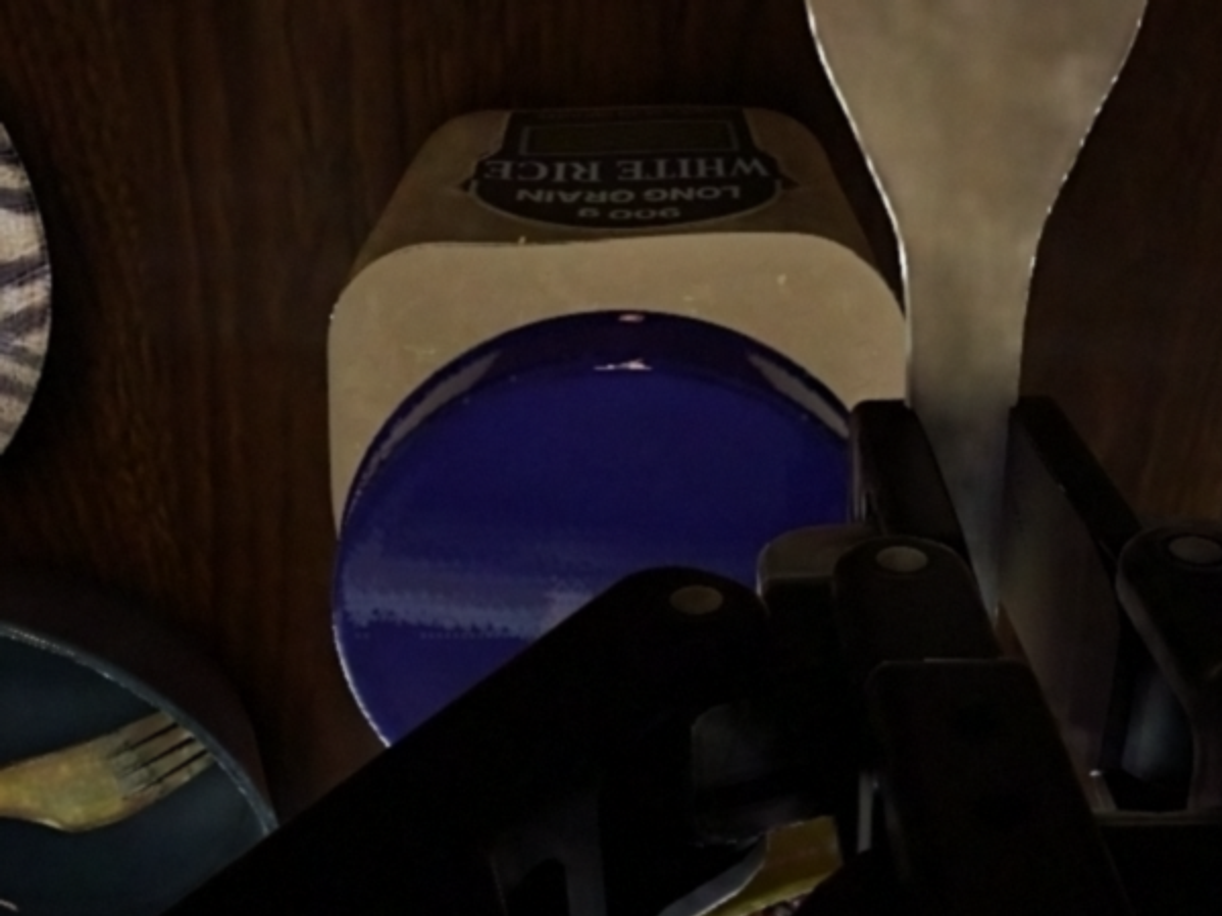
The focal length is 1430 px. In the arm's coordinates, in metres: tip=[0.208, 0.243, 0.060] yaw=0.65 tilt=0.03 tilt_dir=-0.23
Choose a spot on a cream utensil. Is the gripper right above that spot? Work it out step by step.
Cream utensil: pixel (82, 788)
Spot straight below the gripper: (799, 144)
Offset right in the image ≈ -0.193 m
Offset up in the image ≈ -0.170 m
Image right, in the arm's axes = (cos(yaw), sin(yaw)) = (cos(0.65), sin(0.65)) = (0.796, 0.605)
Image up, in the arm's axes = (-sin(yaw), cos(yaw)) = (-0.605, 0.796)
Move = offset right × image right + offset up × image up = -0.193 × (0.796, 0.605) + (-0.170) × (-0.605, 0.796) = (-0.051, -0.252) m
Goal = tip + move = (0.208, 0.243) + (-0.051, -0.252) = (0.157, -0.009) m
Length of the move = √((-0.051)² + (-0.252)²) = 0.257 m
Lined up (within 0.02 m)? 0.257 ≥ 0.02, so no
